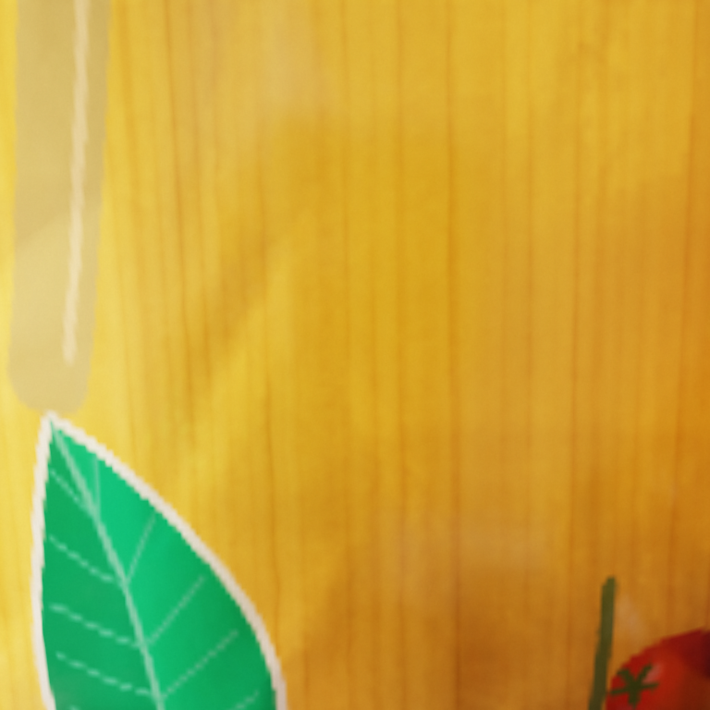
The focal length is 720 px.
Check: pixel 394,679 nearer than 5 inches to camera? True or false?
true

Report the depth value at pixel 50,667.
about 2.6 inches

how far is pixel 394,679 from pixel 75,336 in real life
about 1.5 inches

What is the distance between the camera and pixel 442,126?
about 2.2 inches

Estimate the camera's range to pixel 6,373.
about 2.4 inches

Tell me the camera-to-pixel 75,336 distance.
about 2.3 inches

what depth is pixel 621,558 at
about 2.4 inches

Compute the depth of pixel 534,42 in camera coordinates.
about 2.1 inches

